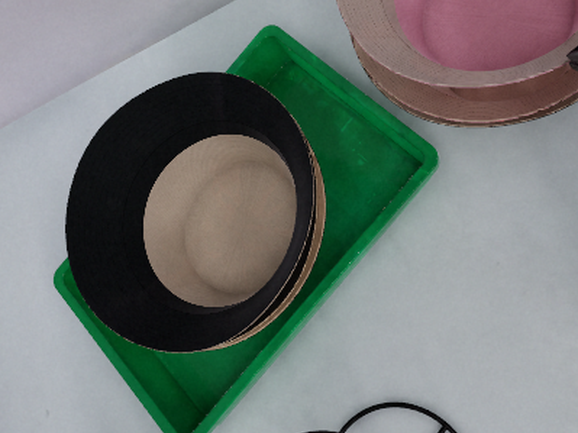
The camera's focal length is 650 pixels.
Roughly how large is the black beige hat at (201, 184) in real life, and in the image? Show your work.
Real span: about 24.8 cm
Opposite edges: (125, 338), (253, 81)
Span in pixels = sqrt((253 - 125)^2 + (338 - 81)^2) = 287 px
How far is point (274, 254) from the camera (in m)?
0.655
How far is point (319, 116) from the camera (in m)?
0.722
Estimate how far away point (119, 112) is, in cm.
61.6
